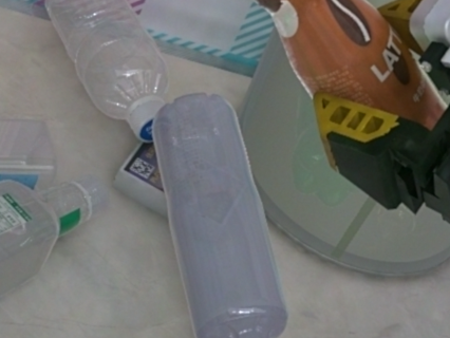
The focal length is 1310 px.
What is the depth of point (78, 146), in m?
0.985
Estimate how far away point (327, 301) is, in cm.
96.9
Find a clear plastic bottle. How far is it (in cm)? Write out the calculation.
Position in the image: (123, 68)
Opposite edges: (72, 60), (140, 23)
Apparent span = sqrt((140 - 72)^2 + (60 - 23)^2) = 77 px
Real span ≈ 6.0 cm
Depth = focal length * real span / apparent span = 1310 * 6.0 / 77 = 102.1 cm
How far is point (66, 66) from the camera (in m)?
1.048
